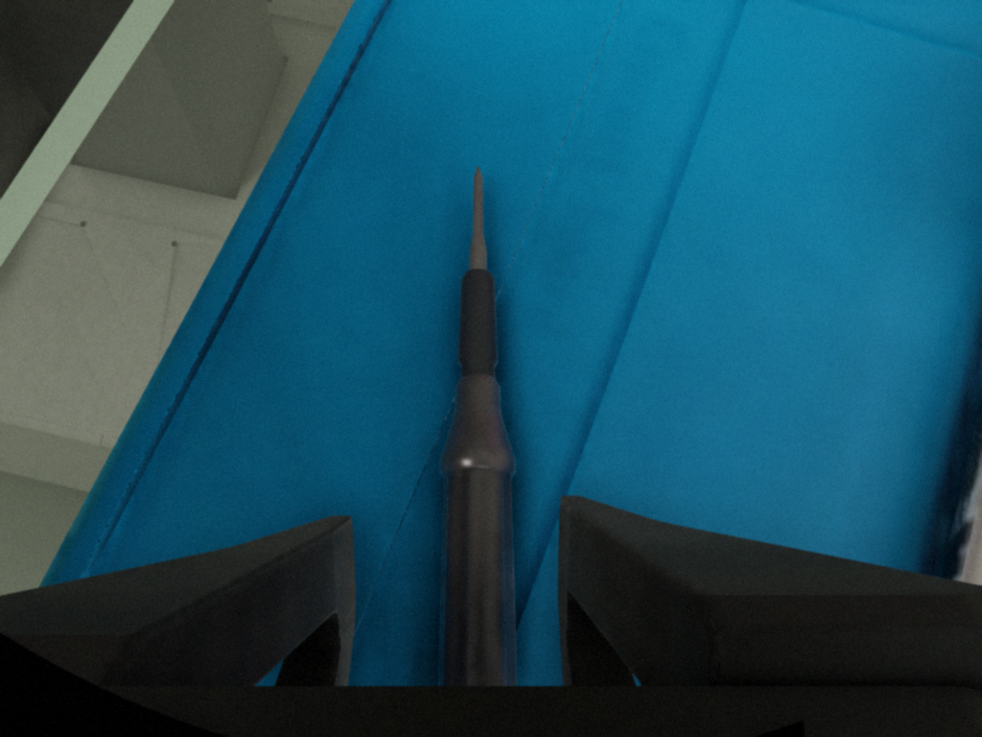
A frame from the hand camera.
To be in line with pixel (438, 444), the fingertips should slide 3 millimetres to the left.
To grasp pixel (784, 4), the jaws have to slide right.
From the fingertips, the distance to pixel (503, 44) comes to 90 millimetres.
